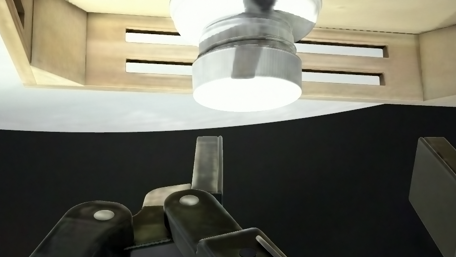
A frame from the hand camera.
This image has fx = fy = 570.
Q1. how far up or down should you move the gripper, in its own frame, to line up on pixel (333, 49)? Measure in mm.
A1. Move the gripper 32mm down.

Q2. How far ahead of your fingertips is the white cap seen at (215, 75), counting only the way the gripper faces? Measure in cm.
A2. Estimated 2.8cm.

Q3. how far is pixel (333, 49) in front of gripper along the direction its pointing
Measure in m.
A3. Something like 0.270m.

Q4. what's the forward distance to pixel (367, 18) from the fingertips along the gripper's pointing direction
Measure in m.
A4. 0.222m more.

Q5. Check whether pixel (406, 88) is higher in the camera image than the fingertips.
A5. Yes.

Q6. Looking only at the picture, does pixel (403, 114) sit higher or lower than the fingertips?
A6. In the picture, pixel (403, 114) appears higher than the fingertips.

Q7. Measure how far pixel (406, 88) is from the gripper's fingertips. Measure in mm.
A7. It measures 243mm.

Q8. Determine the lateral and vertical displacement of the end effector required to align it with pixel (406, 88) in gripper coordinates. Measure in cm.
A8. The gripper should go 9.8cm right and 4.5cm down.

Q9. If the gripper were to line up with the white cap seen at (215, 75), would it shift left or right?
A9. Left, judging by the image.

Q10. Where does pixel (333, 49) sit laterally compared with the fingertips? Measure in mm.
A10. For pixel (333, 49): 57mm right.

